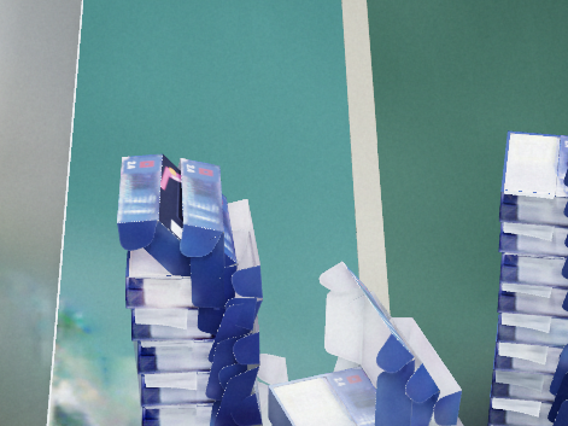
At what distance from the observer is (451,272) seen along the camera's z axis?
4.106 meters

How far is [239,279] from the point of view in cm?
333.4

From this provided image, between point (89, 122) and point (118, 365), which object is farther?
point (89, 122)

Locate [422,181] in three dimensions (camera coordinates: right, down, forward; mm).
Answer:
(193, -44, 4295)

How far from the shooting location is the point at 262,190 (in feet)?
13.991

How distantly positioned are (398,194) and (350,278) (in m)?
1.131

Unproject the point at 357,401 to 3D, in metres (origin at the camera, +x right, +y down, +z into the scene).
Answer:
(0.075, 0.193, 3.154)

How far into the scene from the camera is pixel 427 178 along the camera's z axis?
4303mm

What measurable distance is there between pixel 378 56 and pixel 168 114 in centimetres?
35.6

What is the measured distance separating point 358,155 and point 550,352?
0.806m

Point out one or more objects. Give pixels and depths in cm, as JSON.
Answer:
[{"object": "open blue box", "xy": [368, 409], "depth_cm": 314.2}]

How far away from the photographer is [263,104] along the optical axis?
4.459m

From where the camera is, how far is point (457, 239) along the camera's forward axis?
164.29 inches

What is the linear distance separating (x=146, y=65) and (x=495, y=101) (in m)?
0.516

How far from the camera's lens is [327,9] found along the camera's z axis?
4702mm

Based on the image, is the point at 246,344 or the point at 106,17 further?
the point at 106,17

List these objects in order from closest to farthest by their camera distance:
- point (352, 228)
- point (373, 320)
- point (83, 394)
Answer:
point (373, 320)
point (83, 394)
point (352, 228)

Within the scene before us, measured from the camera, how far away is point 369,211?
422.8cm
